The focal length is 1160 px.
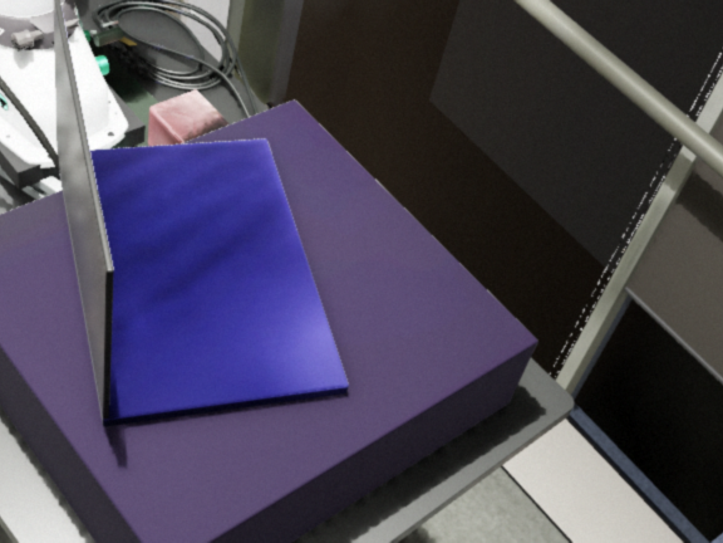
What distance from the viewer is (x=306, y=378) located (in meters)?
1.139

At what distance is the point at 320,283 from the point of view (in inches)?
48.92

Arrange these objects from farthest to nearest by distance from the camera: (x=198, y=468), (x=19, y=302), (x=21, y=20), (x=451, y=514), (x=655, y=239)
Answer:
(x=451, y=514)
(x=655, y=239)
(x=21, y=20)
(x=19, y=302)
(x=198, y=468)

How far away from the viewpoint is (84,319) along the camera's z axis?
3.775 ft

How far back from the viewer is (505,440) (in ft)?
4.263

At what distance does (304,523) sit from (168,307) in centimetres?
25.4

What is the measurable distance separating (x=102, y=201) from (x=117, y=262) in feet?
0.284

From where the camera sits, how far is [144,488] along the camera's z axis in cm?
104.7

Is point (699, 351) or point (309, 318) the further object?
point (699, 351)

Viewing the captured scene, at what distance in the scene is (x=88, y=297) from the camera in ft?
3.563

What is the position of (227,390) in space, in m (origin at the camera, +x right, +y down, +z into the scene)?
(-0.128, 0.114, 1.113)

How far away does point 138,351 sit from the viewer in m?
1.125

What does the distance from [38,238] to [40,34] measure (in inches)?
9.87

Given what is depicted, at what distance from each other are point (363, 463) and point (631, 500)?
145.1 centimetres

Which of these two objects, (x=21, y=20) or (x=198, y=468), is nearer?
(x=198, y=468)

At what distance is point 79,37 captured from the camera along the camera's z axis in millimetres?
1367

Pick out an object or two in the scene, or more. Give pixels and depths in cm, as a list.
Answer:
- laptop (185, 259): 121.1 cm
- cable coil (158, 78): 158.4 cm

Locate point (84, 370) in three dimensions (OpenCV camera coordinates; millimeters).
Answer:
(-266, 95, 1118)
